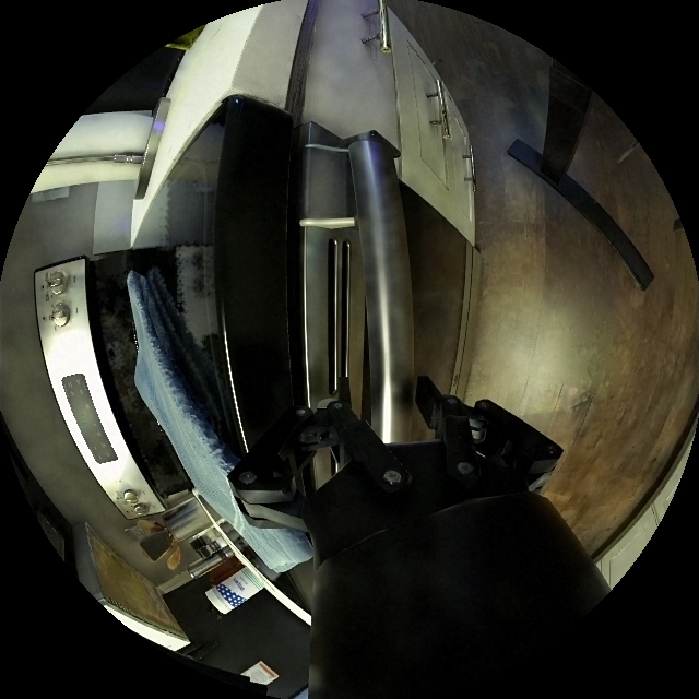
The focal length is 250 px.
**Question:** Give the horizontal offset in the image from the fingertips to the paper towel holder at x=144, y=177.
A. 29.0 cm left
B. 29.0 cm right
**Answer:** A

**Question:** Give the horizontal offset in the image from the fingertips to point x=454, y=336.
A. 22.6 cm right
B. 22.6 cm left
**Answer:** A

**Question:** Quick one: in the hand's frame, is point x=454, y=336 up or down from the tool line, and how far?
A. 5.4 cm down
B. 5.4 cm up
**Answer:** A

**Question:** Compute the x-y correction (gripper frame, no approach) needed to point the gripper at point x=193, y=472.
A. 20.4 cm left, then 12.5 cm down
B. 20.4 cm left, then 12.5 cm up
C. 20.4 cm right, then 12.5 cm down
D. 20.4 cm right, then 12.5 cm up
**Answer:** A

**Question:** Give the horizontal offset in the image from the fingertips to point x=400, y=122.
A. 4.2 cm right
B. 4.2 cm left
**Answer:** A

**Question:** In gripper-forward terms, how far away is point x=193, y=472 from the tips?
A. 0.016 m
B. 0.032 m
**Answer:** A

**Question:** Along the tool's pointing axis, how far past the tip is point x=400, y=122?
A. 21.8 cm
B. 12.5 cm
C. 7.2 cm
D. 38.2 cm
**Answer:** B

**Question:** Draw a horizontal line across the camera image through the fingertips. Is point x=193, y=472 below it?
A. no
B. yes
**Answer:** B

